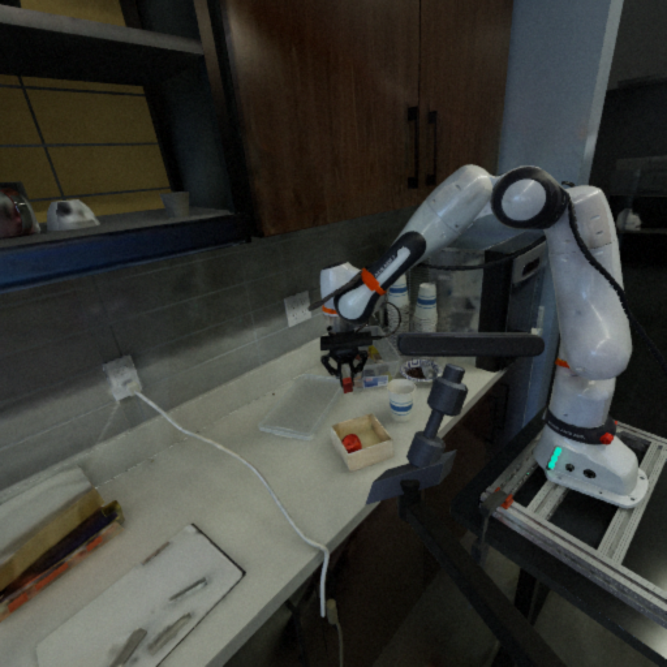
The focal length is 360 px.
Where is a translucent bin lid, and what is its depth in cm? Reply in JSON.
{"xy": [292, 422], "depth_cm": 116.1}
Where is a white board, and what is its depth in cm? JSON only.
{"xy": [128, 612], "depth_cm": 67.9}
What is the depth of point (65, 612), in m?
0.69
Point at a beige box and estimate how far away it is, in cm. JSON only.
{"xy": [370, 452], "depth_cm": 95.1}
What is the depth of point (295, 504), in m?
0.88
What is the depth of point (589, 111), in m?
1.25
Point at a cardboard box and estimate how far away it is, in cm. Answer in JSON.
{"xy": [94, 532], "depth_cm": 79.8}
